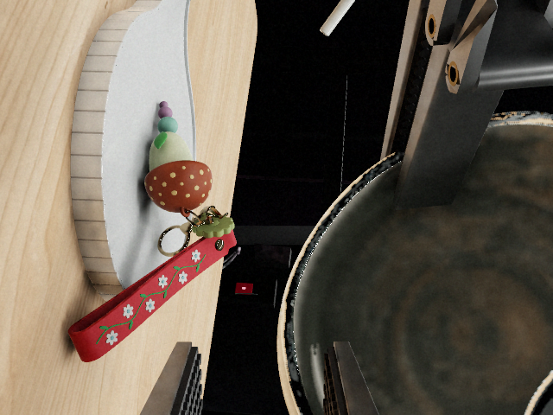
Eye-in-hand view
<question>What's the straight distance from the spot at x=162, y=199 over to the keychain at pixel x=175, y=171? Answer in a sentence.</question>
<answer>The 3D distance between the spot at x=162, y=199 and the keychain at pixel x=175, y=171 comes to 17 millimetres.</answer>
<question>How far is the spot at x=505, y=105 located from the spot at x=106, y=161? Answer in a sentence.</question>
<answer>The spot at x=505, y=105 and the spot at x=106, y=161 are 1716 millimetres apart.</answer>
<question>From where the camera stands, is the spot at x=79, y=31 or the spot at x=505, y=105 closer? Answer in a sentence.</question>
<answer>Measured from the camera, the closer of the spot at x=79, y=31 and the spot at x=505, y=105 is the spot at x=79, y=31.</answer>
